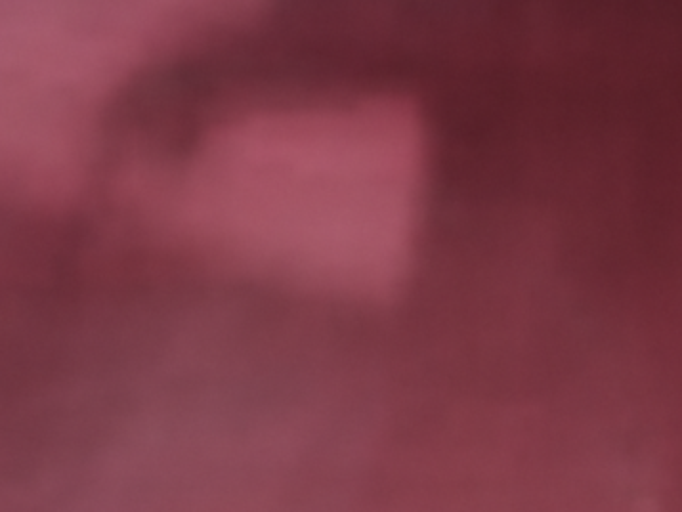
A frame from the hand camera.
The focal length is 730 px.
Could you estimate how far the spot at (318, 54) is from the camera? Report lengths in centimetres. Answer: 6.5 cm.
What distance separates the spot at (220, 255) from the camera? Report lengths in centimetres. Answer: 6.6 cm.
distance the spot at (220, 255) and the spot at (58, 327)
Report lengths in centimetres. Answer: 1.7 cm.
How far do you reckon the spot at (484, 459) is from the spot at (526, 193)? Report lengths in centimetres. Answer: 2.4 cm.
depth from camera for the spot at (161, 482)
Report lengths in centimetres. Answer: 6.8 cm.
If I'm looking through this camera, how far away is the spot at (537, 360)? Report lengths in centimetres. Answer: 6.6 cm.
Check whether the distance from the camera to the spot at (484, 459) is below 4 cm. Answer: No.
